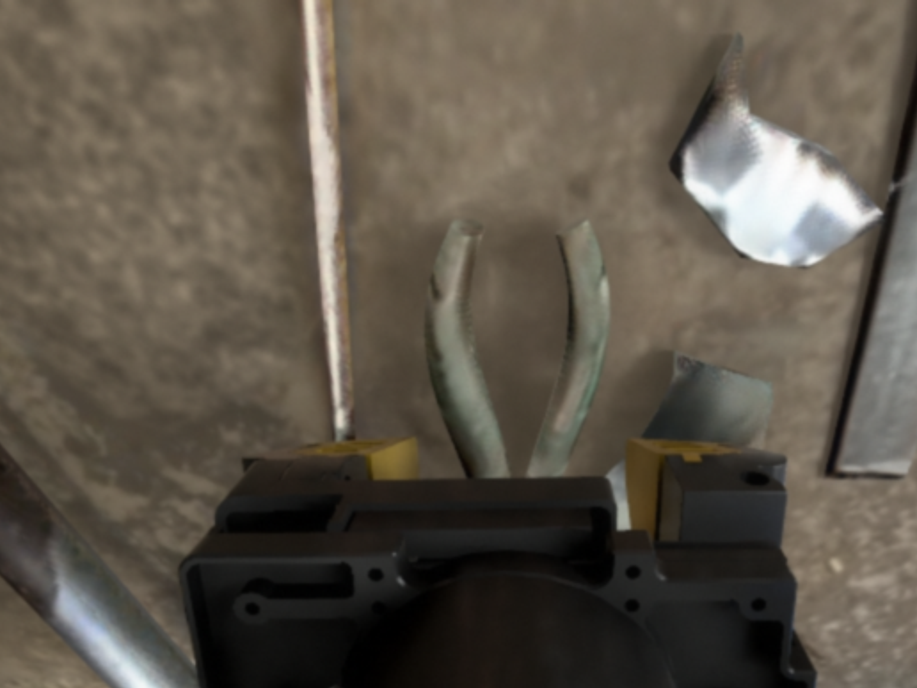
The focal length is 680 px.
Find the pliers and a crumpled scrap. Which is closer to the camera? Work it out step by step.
Pliers: pixel (477, 461), depth: about 21.8 cm
Crumpled scrap: pixel (804, 203), depth: about 18.5 cm
Compare the depths: 18.5 < 21.8
Closer to the camera: crumpled scrap
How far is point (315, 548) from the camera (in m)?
0.107
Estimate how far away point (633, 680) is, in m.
0.095
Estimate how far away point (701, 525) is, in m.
0.132
